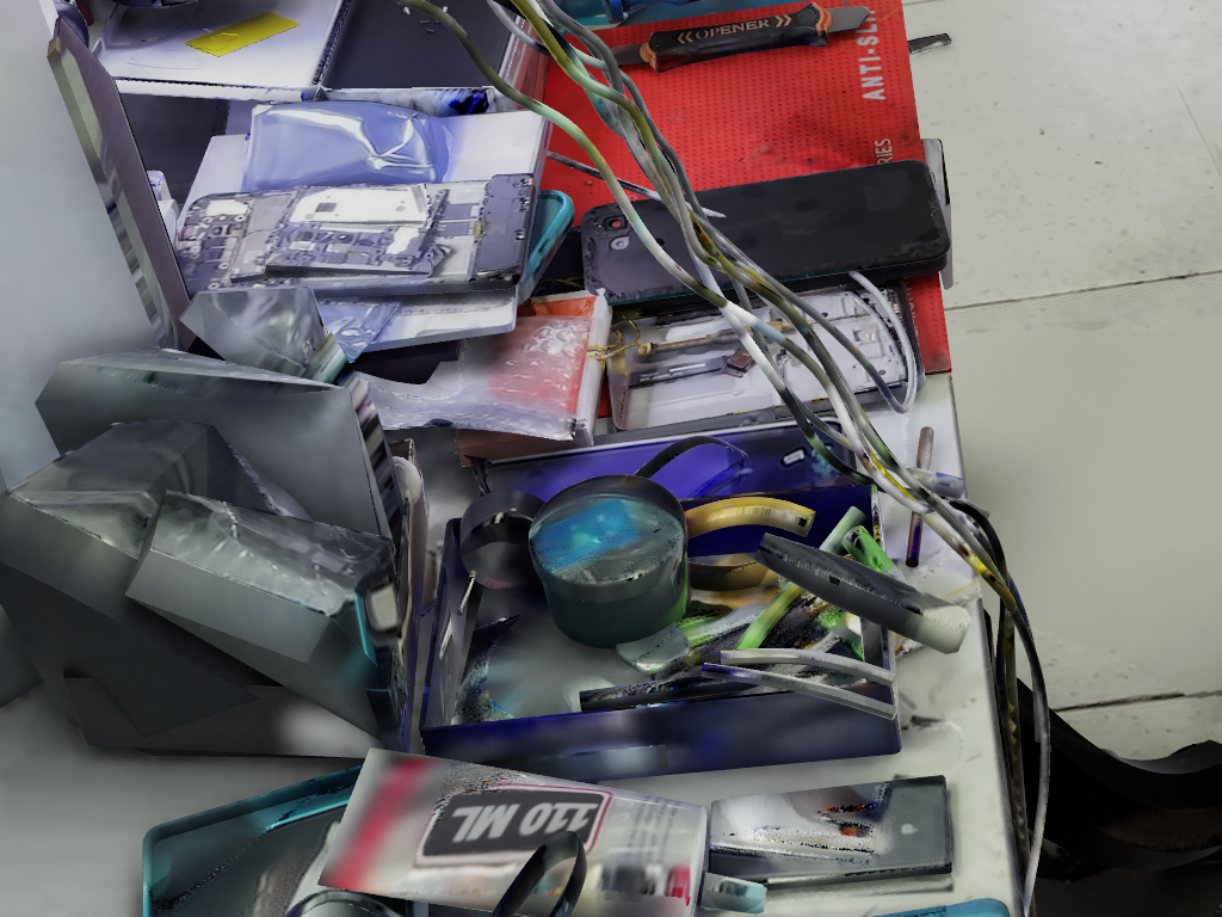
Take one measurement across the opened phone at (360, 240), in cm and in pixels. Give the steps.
True size ≈ 16.4 cm
Opposite edges: (177, 251), (532, 230)
Size in the image = √((532 − 177)² + (251 − 230)²) = 356 px
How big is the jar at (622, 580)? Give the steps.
True size ≈ 7.0 cm
Opposite edges: (588, 478), (642, 638)
Size in the image = √((642 − 588)² + (638 − 478)²) = 169 px
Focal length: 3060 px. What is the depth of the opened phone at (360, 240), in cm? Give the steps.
Distance = focal length × true size / size in the image = 3060 × 16.4 / 356 = 141.0 cm
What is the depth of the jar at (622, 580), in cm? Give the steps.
Distance = focal length × true size / size in the image = 3060 × 7.0 / 169 = 126.7 cm
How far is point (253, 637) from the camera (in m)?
1.173
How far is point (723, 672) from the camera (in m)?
1.178
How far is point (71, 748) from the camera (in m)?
1.270
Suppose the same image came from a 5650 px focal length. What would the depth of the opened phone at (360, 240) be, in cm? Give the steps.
Distance = focal length × true size / size in the image = 5650 × 16.4 / 356 = 260.3 cm
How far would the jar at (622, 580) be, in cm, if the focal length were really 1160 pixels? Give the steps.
Distance = focal length × true size / size in the image = 1160 × 7.0 / 169 = 48.0 cm
